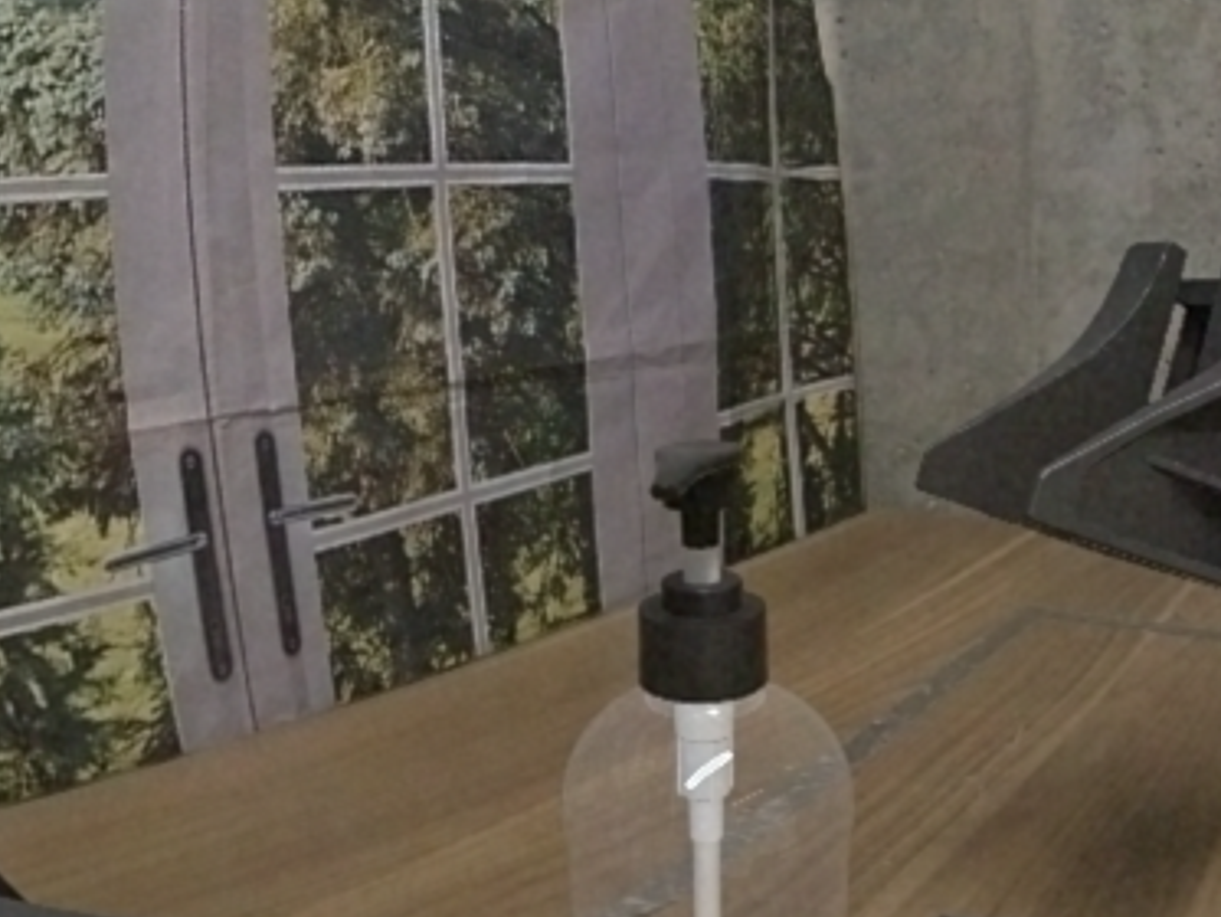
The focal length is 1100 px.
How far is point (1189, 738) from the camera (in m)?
0.489
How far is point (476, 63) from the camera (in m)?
0.674
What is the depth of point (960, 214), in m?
0.974
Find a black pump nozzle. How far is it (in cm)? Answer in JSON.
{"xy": [721, 620], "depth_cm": 23.2}
